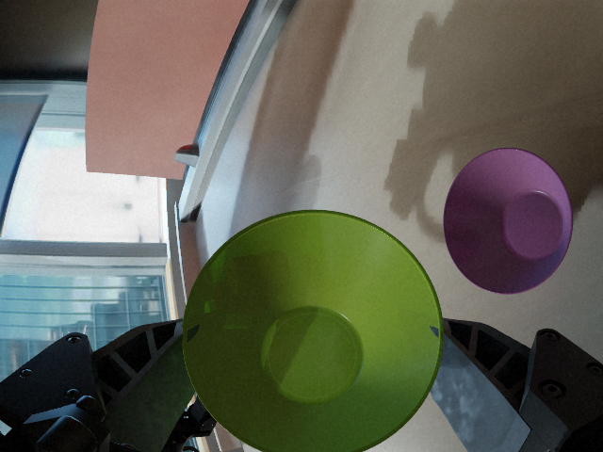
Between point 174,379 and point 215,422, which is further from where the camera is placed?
point 215,422

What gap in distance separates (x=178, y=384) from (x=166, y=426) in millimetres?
13

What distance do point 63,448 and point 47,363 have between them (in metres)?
0.041

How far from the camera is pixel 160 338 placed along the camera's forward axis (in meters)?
0.083

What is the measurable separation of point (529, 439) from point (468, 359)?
29 mm

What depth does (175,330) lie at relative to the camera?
0.263 ft

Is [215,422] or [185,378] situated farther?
[215,422]

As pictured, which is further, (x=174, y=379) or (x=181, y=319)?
(x=181, y=319)

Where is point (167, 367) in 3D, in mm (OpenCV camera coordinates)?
(-35, 37, 66)

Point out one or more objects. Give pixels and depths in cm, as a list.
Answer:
- purple plastic cup (487, 199): 17.6 cm
- green plastic cup (326, 287): 14.0 cm

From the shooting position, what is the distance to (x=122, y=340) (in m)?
0.069

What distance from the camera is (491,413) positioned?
0.047 metres

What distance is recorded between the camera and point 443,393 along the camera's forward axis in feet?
0.230

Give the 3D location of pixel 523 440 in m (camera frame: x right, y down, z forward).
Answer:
(0.042, 0.040, 0.034)

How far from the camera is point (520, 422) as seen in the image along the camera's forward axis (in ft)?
0.121

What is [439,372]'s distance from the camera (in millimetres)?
74

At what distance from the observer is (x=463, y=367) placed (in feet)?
0.204
